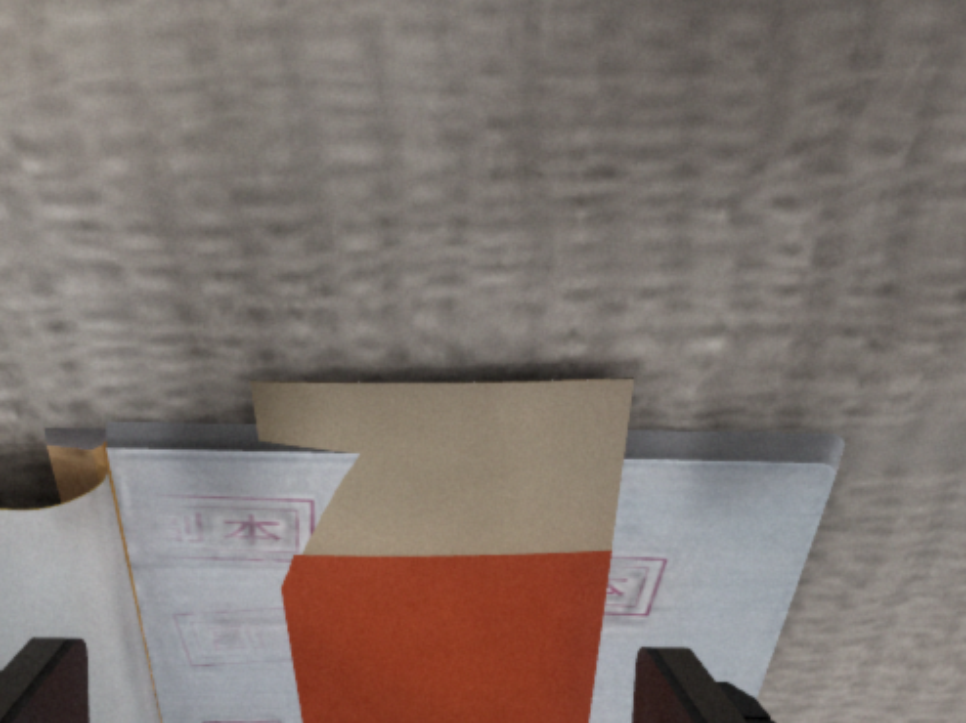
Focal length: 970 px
The three-part move needed to put the fingertips on the spot at pixel x=225, y=460 is 2 cm to the left, 3 cm up and 3 cm forward.
The planar move that aligns the end effector with the spot at pixel x=742, y=546 is 7 cm to the right and 1 cm up.
The spot at pixel x=708, y=645 sits 9 cm from the gripper's fingertips.
The approach-axis offset between the TCP and the spot at pixel x=742, y=546 is 4 cm.
